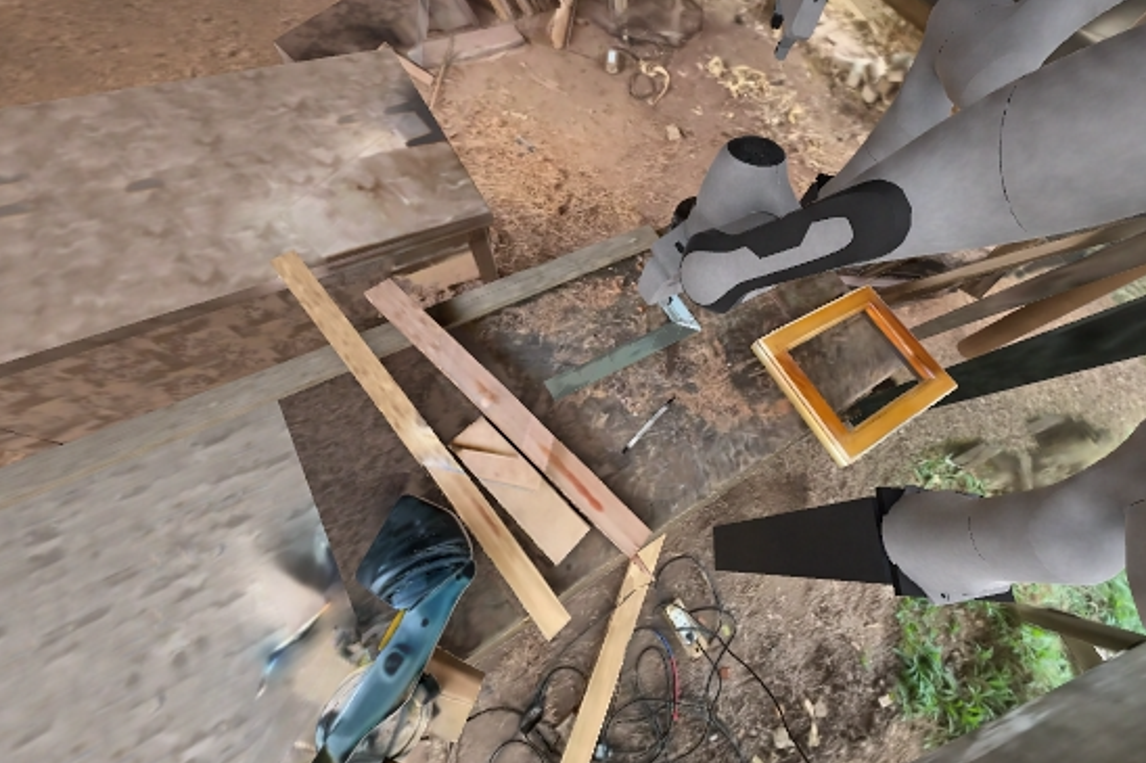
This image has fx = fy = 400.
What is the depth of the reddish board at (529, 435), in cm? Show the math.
True size ≈ 59.7 cm
Edges: (377, 284), (641, 546)
Size in the image = √((641 - 377)² + (546 - 284)²) = 372 px
Distance from the camera = focal length · true size / size in the image = 400 · 59.7 / 372 = 64.2 cm
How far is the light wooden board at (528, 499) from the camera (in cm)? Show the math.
True size ≈ 24.3 cm
Edges: (462, 430), (574, 547)
Size in the image = √((574 - 462)² + (547 - 430)²) = 162 px
Distance from the camera = focal length · true size / size in the image = 400 · 24.3 / 162 = 60.0 cm
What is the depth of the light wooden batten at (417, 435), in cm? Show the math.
True size ≈ 71.9 cm
Edges: (284, 253), (560, 629)
Size in the image = √((560 - 284)² + (629 - 253)²) = 466 px
Distance from the camera = focal length · true size / size in the image = 400 · 71.9 / 466 = 61.7 cm
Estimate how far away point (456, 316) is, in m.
0.697
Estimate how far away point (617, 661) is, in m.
1.208
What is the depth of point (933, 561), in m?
0.597
